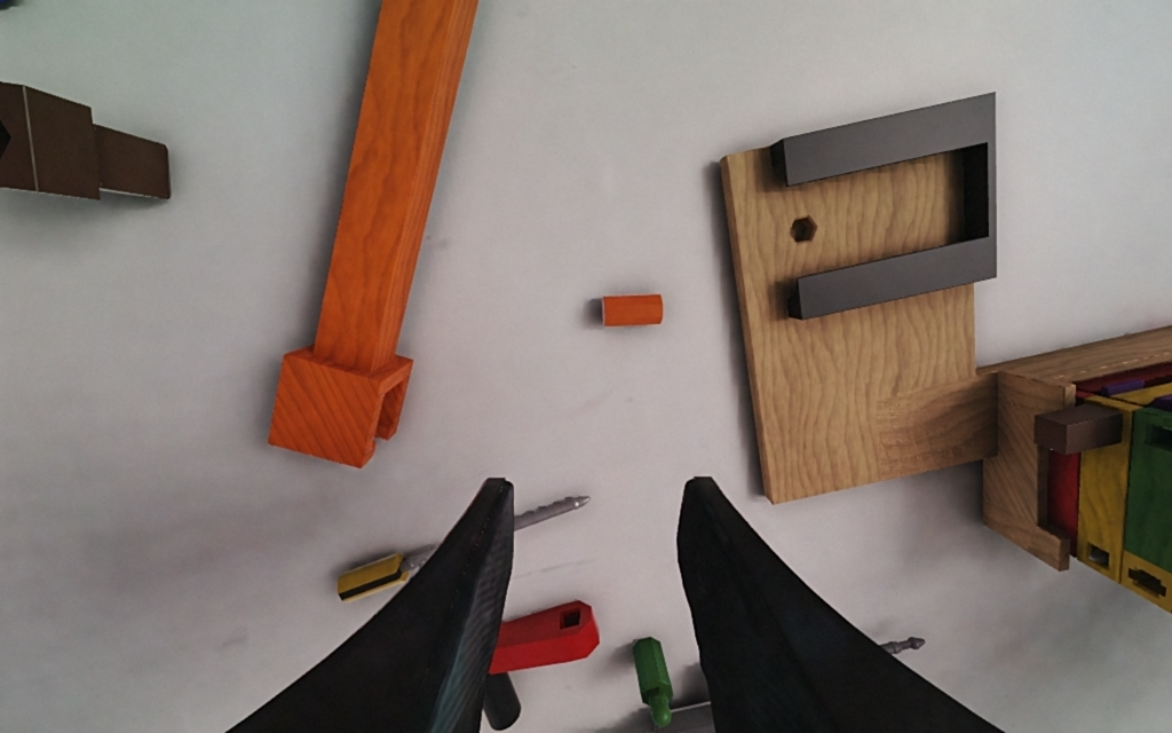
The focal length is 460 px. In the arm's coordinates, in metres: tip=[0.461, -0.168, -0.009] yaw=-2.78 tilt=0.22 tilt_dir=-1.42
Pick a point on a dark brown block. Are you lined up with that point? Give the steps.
Dark brown block: pixel (63, 158)
Where the gripper would land: (582, 400)
Error right in the picture ≈ -0.146 m
Error up in the picture ≈ 0.086 m
Picture right, in the arm's axes = (cos(yaw), sin(yaw)) = (cos(-2.78), sin(-2.78)) = (-0.935, -0.354)
Picture up, in the arm's axes = (-sin(yaw), cos(yaw)) = (0.354, -0.935)
Move = error right · picture right + error up · picture up = -0.146 · (-0.935, -0.354) + 0.086 · (0.354, -0.935) = (0.167, -0.029) m
Target = tip + move = (0.461, -0.168) + (0.167, -0.029) = (0.628, -0.197) m
Length of the move = √(0.167² + (-0.029)²) = 0.169 m
Lined up (within 0.02 m)? 0.169 ≥ 0.02, so no
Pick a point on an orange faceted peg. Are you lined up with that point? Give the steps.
Orange faceted peg: pixel (618, 307)
Where the gripper would land: (582, 400)
Error right in the picture ≈ 0.014 m
Error up in the picture ≈ 0.041 m
Picture right, in the arm's axes = (cos(yaw), sin(yaw)) = (cos(-2.78), sin(-2.78)) = (-0.935, -0.354)
Picture up, in the arm's axes = (-sin(yaw), cos(yaw)) = (0.354, -0.935)
Move = error right · picture right + error up · picture up = 0.014 · (-0.935, -0.354) + 0.041 · (0.354, -0.935) = (0.001, -0.043) m
Target = tip + move = (0.461, -0.168) + (0.001, -0.043) = (0.462, -0.211) m
Length of the move = √(0.001² + (-0.043)²) = 0.043 m
Lined up (within 0.02 m)? 0.043 ≥ 0.02, so no
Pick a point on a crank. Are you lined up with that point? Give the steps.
Crank: pixel (523, 635)
Where the gripper would land: (582, 400)
Error right in the picture ≈ -0.028 m
Error up in the picture ≈ -0.104 m
Picture right, in the arm's axes = (cos(yaw), sin(yaw)) = (cos(-2.78), sin(-2.78)) = (-0.935, -0.354)
Picture up, in the arm's axes = (-sin(yaw), cos(yaw)) = (0.354, -0.935)
Move = error right · picture right + error up · picture up = -0.028 · (-0.935, -0.354) + (-0.104) · (0.354, -0.935) = (-0.011, 0.107) m
Target = tip + move = (0.461, -0.168) + (-0.011, 0.107) = (0.450, -0.061) m
Length of the move = √((-0.011)² + 0.107²) = 0.108 m
Lined up (within 0.02 m)? 0.108 ≥ 0.02, so no
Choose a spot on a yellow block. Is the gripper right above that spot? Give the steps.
Yellow block: pixel (1110, 475)
Where the gripper would land: (582, 400)
Error right in the picture ≈ 0.185 m
Error up in the picture ≈ -0.017 m
Picture right, in the arm's axes = (cos(yaw), sin(yaw)) = (cos(-2.78), sin(-2.78)) = (-0.935, -0.354)
Picture up, in the arm's axes = (-sin(yaw), cos(yaw)) = (0.354, -0.935)
Move = error right · picture right + error up · picture up = 0.185 · (-0.935, -0.354) + (-0.017) · (0.354, -0.935) = (-0.179, -0.050) m
Target = tip + move = (0.461, -0.168) + (-0.179, -0.050) = (0.282, -0.218) m
Length of the move = √((-0.179)² + (-0.050)²) = 0.186 m
Lined up (within 0.02 m)? 0.186 ≥ 0.02, so no
